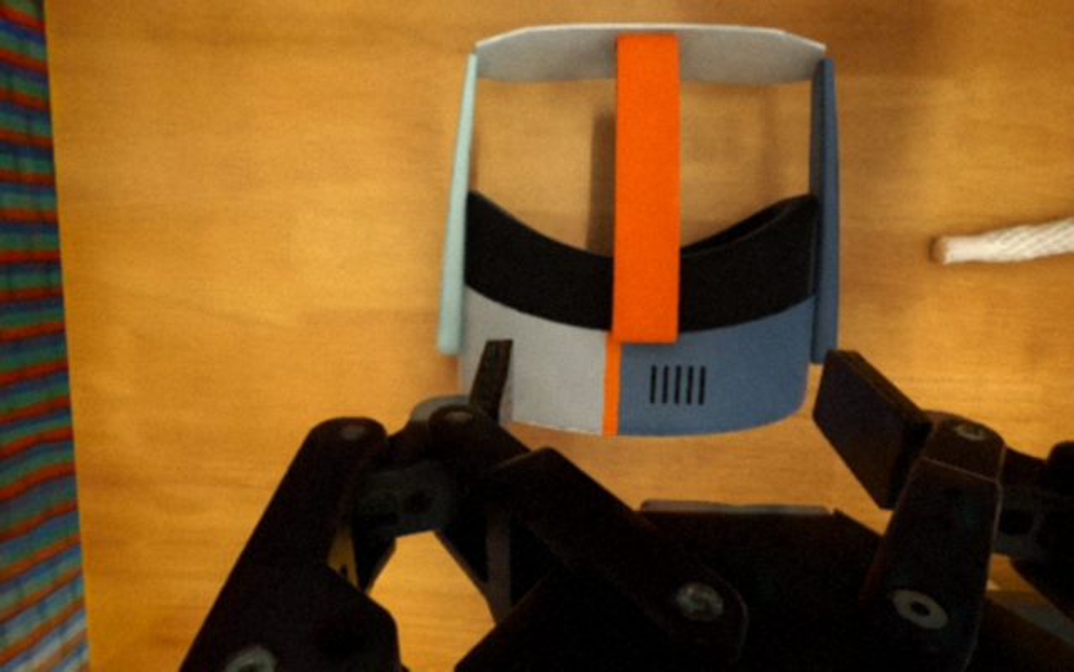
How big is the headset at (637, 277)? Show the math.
Real span ≈ 17.2 cm
Edge pixels: (637, 23), (637, 436)
Span in pixels = 436 − 23 = 413 px
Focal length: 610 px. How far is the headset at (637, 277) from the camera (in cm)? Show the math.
Distance = focal length × real span ÷ span in pixels = 610 × 17.2 ÷ 413 = 25.4 cm
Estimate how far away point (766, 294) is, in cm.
25.0
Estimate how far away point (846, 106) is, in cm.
31.5
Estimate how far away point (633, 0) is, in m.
0.31
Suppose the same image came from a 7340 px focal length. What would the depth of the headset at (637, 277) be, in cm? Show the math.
Distance = focal length × real span ÷ span in pixels = 7340 × 17.2 ÷ 413 = 305.7 cm
